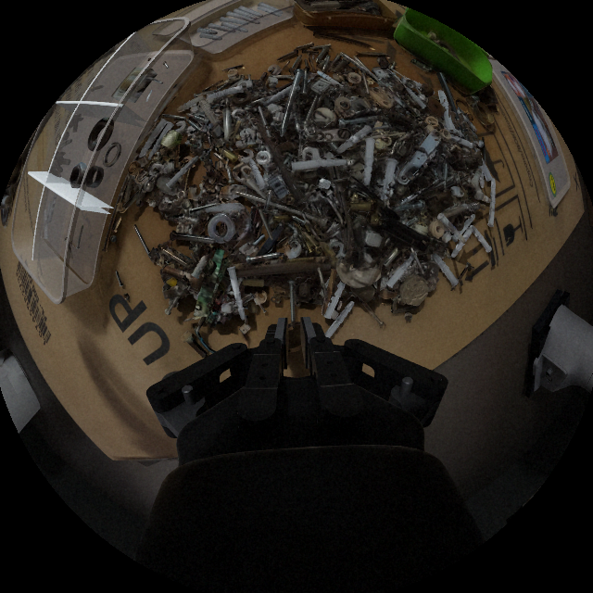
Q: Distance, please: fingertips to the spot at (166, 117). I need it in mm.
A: Around 226 mm
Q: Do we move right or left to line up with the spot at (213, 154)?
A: Left
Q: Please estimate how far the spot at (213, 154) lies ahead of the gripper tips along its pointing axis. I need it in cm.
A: Around 2.2 cm
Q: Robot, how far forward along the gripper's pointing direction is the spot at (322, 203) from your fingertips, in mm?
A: Around 26 mm
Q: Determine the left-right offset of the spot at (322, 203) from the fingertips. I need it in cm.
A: Right 2.3 cm
